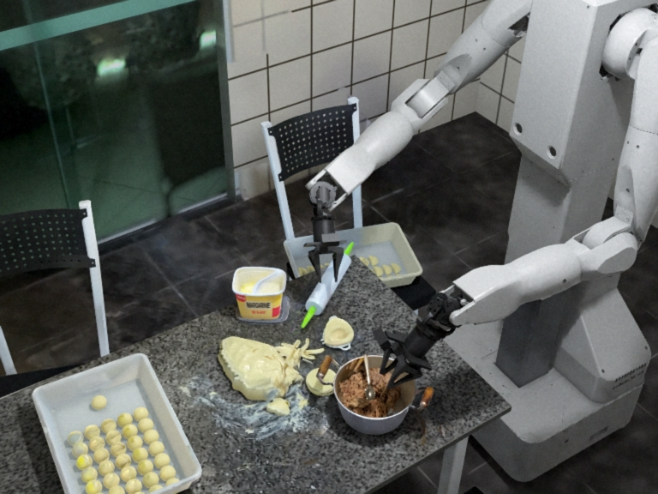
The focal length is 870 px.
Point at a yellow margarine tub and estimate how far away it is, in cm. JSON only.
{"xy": [259, 285], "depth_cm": 227.4}
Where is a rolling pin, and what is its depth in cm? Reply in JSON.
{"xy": [318, 304], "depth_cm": 223.3}
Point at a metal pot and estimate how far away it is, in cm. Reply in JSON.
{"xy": [402, 405], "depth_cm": 203.4}
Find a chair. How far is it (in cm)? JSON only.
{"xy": [84, 262], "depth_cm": 242.1}
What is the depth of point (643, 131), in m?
1.87
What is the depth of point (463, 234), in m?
3.64
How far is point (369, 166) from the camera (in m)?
2.24
